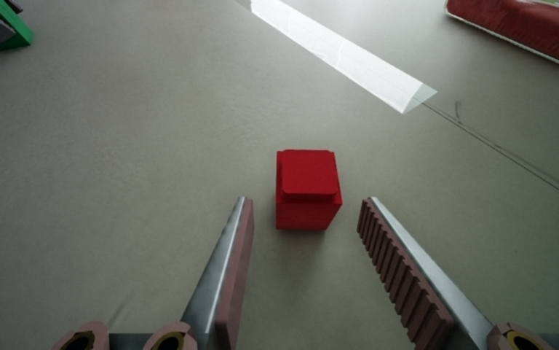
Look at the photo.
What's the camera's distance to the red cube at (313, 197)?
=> Approximately 9.9 centimetres.
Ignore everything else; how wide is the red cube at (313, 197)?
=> Roughly 3.2 centimetres.
